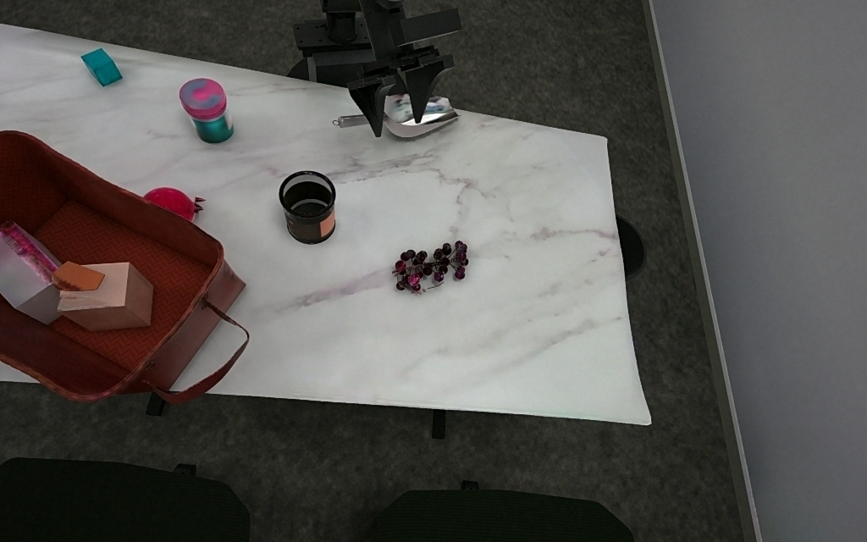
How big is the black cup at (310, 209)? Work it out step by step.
Real size ≈ 12.9 cm
Endpoints: (300, 171), (320, 242)
Size in pixels = √((320 - 300)² + (242 - 171)²) = 74 px
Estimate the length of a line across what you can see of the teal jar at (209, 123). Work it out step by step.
Real size ≈ 6.6 cm
Endpoints: (194, 128), (231, 118)
Size in pixels = √((231 - 194)² + (128 - 118)²) = 38 px
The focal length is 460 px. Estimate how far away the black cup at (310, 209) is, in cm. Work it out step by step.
Depth = focal length × real size / size in pixels = 460 × 12.9 / 74 = 80.2 cm
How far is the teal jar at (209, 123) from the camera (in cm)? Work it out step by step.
Depth = focal length × real size / size in pixels = 460 × 6.6 / 38 = 79.9 cm
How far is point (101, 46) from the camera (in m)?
0.926
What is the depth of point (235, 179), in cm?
84.7
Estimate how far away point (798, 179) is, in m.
1.431
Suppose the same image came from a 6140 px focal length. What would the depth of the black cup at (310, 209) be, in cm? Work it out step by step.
Depth = focal length × real size / size in pixels = 6140 × 12.9 / 74 = 1070.4 cm
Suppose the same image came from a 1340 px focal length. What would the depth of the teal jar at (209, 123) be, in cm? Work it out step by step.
Depth = focal length × real size / size in pixels = 1340 × 6.6 / 38 = 232.7 cm
